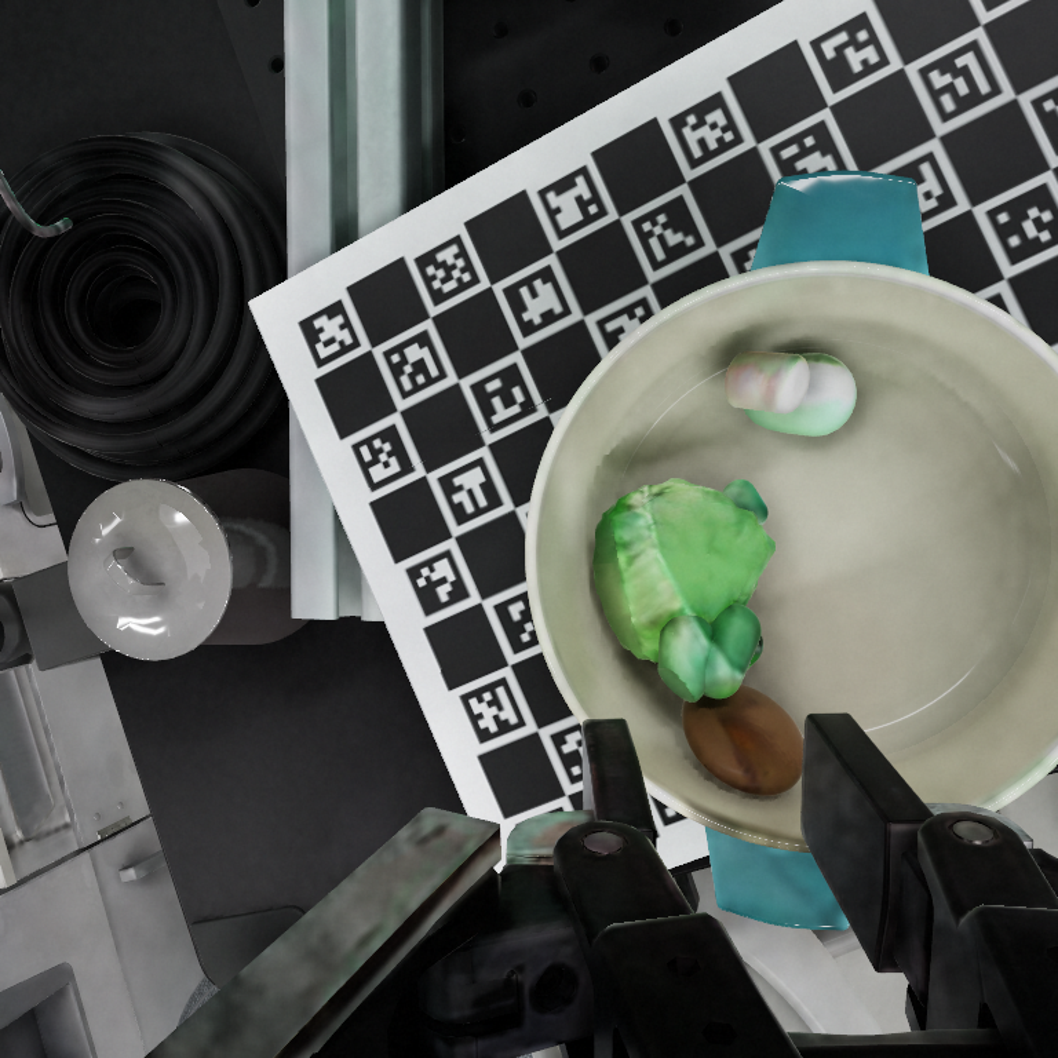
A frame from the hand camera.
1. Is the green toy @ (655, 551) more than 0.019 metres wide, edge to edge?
yes
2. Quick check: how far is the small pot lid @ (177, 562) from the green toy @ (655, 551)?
0.147 metres
